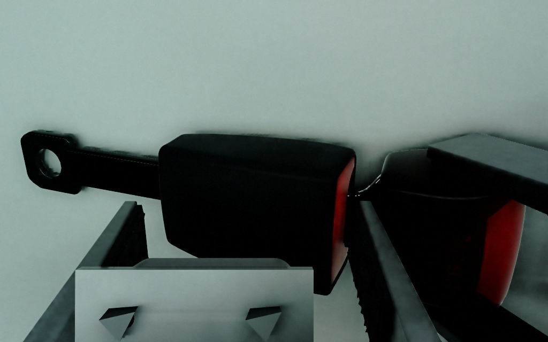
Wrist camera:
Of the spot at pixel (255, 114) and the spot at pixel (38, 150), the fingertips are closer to the spot at pixel (255, 114).
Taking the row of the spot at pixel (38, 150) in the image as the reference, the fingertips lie below it.
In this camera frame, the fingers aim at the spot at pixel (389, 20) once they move up.
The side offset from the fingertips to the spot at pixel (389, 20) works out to 5 cm to the right.
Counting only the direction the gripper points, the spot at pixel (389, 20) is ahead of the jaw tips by 2 cm.
